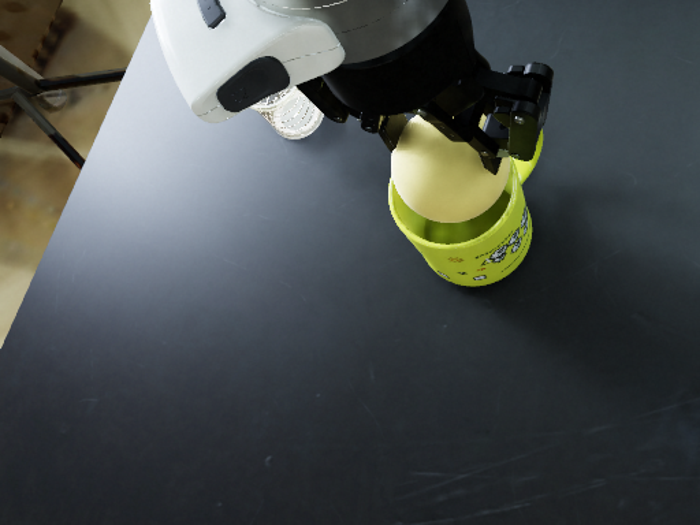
**Question:** Which is further into the scene, the point at x=528, y=425 or the point at x=167, y=375?
**Answer:** The point at x=167, y=375.

**Question:** Which is further into the scene, the point at x=666, y=200 or the point at x=345, y=171?
**Answer:** The point at x=345, y=171.

**Question:** camera to the point at x=689, y=96 distance pls
Report lengths in centimetres.
**Answer:** 59.4 cm.

**Question:** distance camera the point at x=641, y=23
Report lengths in centimetres.
**Answer:** 62.3 cm.

**Question:** Estimate the distance that separates the point at x=528, y=425 and the point at x=505, y=404. Report lengths in centimetres.
**Answer:** 2.2 cm.

**Question:** Can you measure the point at x=689, y=96 to the point at x=167, y=375? Report lengths in centimetres.
**Answer:** 46.0 cm.

